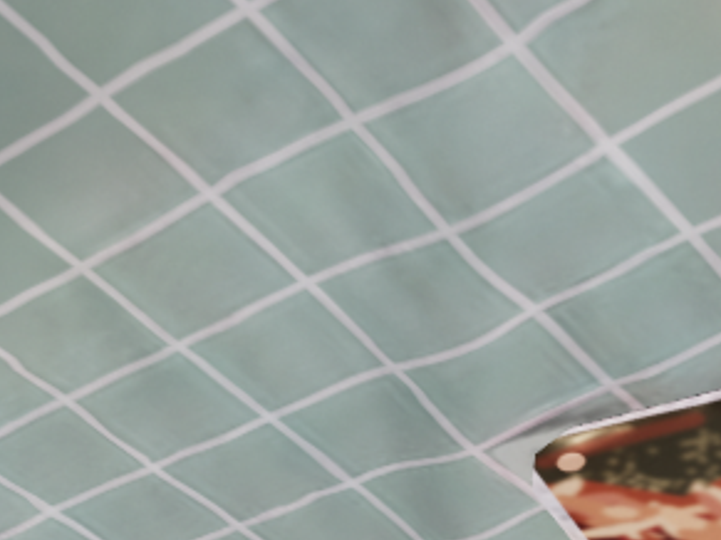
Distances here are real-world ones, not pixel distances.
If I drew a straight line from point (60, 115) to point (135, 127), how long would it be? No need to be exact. 2 cm
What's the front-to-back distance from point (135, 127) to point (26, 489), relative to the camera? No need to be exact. 12 cm
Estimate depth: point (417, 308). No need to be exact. 40 cm
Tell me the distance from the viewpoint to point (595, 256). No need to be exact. 38 cm
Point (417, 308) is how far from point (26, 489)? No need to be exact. 16 cm
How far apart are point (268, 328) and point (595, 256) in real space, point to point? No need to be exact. 9 cm
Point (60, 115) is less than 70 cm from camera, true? yes
